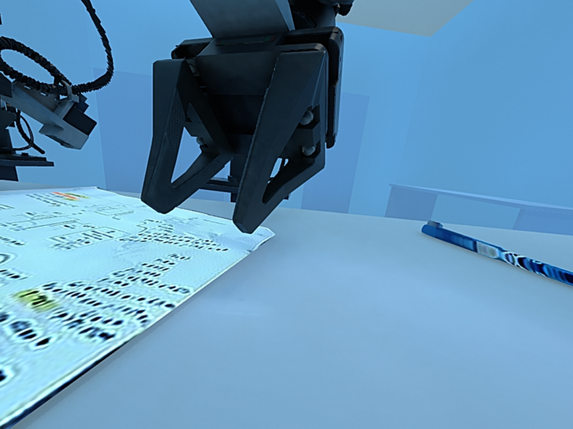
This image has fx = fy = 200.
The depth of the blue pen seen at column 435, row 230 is 22.8 cm.
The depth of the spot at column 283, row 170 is 11.8 cm.
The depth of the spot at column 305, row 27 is 12.9 cm.
